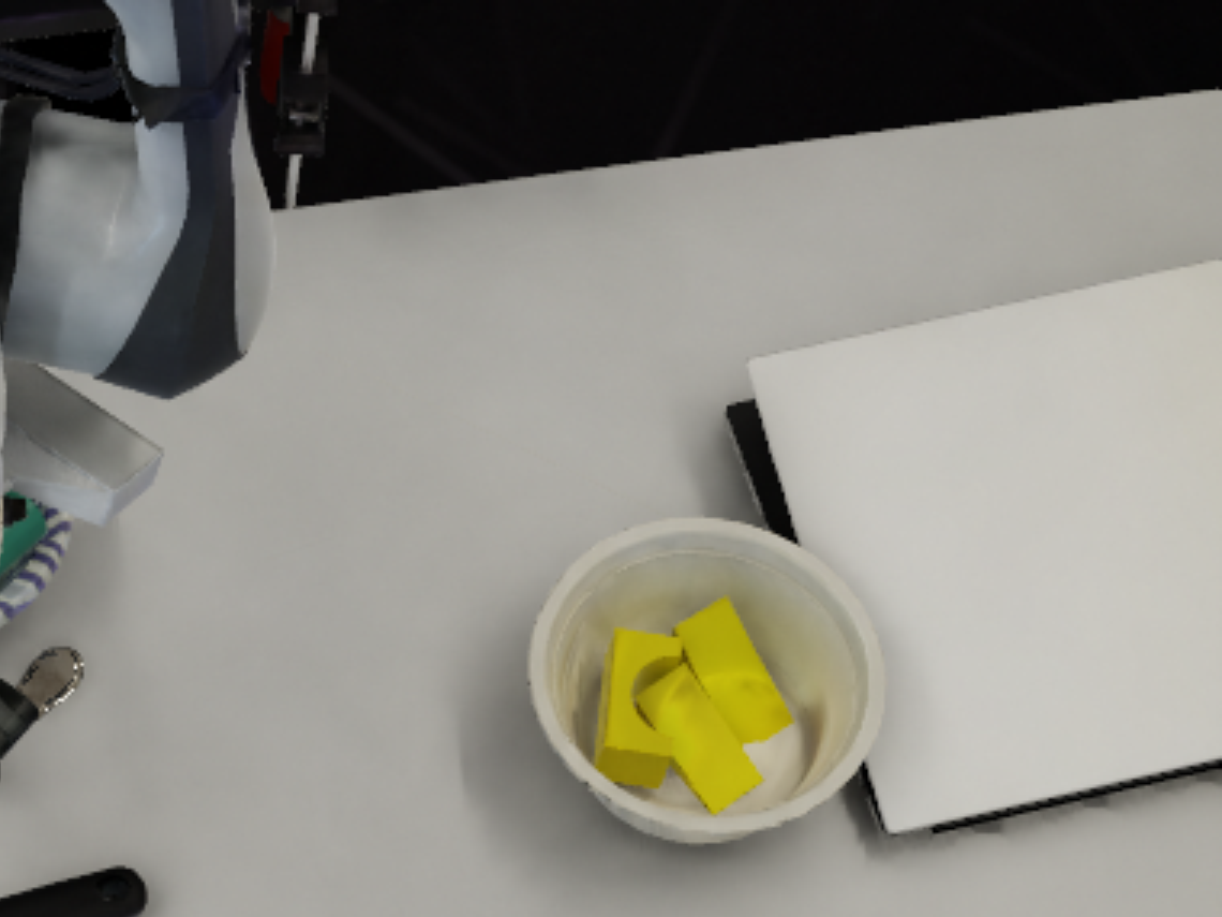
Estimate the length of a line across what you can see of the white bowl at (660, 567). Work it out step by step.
Real span ≈ 15.3 cm
Edges: (583, 553), (827, 797)
Span in the image = √((827 − 583)² + (797 − 553)²) = 345 px
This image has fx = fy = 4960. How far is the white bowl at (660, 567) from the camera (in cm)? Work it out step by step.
Distance = focal length × real span ÷ span in the image = 4960 × 15.3 ÷ 345 = 220.0 cm
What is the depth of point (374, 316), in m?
2.290
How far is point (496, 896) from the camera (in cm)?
214.8
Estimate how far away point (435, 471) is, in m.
2.251
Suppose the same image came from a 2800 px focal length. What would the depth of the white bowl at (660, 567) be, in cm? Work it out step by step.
Distance = focal length × real span ÷ span in the image = 2800 × 15.3 ÷ 345 = 124.2 cm
